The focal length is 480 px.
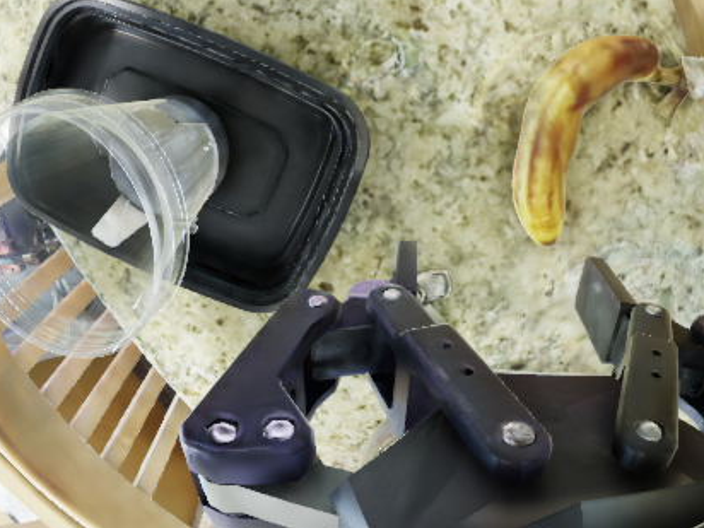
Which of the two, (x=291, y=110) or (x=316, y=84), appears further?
(x=291, y=110)

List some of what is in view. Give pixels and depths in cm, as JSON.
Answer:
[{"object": "clear container", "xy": [134, 176], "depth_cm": 14.5}]

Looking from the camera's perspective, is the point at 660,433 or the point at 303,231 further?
the point at 303,231

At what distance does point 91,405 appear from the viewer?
43.7cm

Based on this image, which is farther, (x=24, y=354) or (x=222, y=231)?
(x=24, y=354)

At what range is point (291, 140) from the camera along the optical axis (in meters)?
0.300

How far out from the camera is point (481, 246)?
33.4 cm

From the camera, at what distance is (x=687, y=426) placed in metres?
0.077

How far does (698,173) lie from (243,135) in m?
0.346

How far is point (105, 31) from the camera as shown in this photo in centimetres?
26.5

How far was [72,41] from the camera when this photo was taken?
25.1cm

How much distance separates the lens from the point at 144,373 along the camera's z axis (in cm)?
157.2

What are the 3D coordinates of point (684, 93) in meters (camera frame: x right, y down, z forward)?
(0.238, -0.123, 0.272)

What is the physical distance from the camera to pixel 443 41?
27.4 centimetres

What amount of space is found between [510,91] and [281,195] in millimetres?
166

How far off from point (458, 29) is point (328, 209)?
0.139 meters

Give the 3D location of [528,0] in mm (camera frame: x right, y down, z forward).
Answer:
(111, -169, 261)

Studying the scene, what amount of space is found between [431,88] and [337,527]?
0.885 ft
